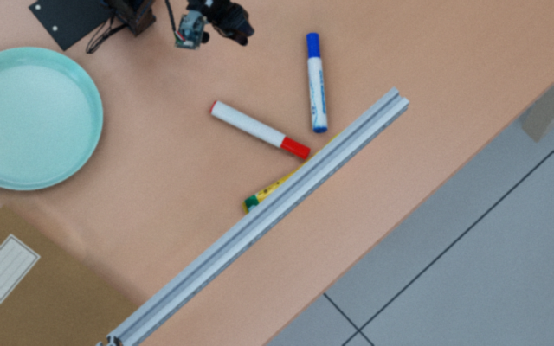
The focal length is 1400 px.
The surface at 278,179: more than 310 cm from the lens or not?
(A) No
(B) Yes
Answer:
A
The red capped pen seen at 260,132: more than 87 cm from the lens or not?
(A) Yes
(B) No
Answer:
A
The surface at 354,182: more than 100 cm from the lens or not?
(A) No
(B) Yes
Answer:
B
